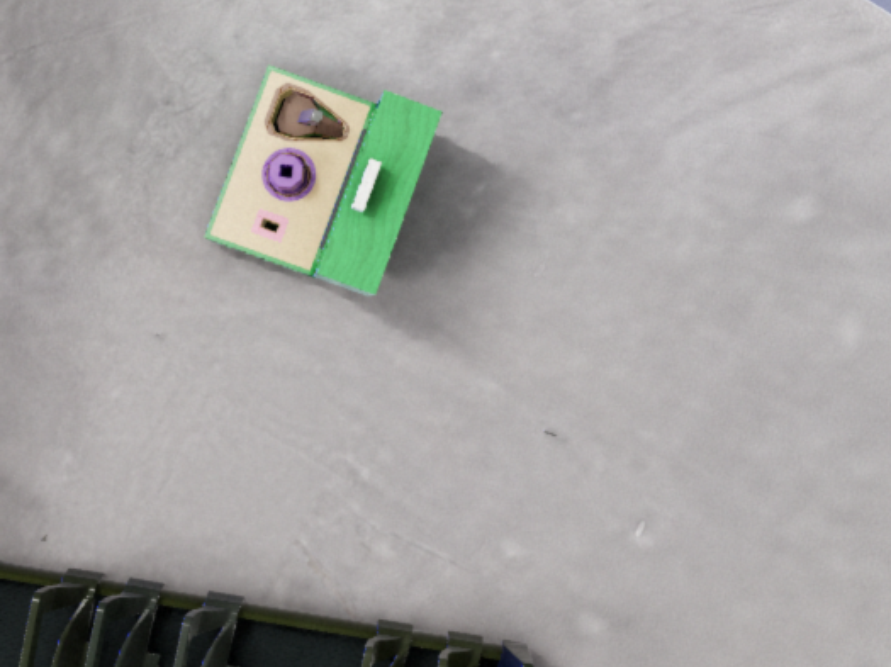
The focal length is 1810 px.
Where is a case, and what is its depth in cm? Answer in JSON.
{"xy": [343, 216], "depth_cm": 106.5}
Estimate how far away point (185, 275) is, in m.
1.15
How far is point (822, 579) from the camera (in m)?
1.17
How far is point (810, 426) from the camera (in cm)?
117.2
